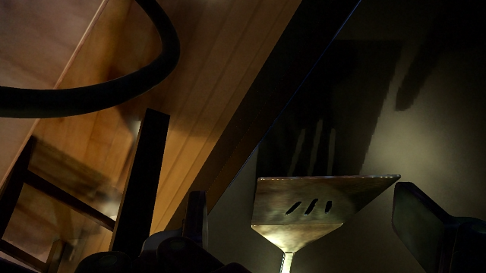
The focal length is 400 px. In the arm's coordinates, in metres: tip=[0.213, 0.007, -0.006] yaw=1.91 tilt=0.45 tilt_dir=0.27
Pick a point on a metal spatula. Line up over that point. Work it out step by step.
Metal spatula: at (272, 214)
Going straight down, the gripper lands at: (289, 147)
Error right in the picture ≈ -0.008 m
Error up in the picture ≈ -0.033 m
Picture right, in the arm's axes = (cos(yaw), sin(yaw)) = (cos(1.91), sin(1.91)) = (-0.333, 0.943)
Picture up, in the arm's axes = (-sin(yaw), cos(yaw)) = (-0.943, -0.333)
Move = error right × picture right + error up × picture up = -0.008 × (-0.333, 0.943) + (-0.033) × (-0.943, -0.333) = (0.034, 0.003) m
New position = tip + move = (0.213, 0.007) + (0.034, 0.003) = (0.247, 0.010) m
Distance to move = √(0.034² + 0.003²) = 0.034 m
Already lined up (within 0.02 m)? 0.034 ≥ 0.02, so no
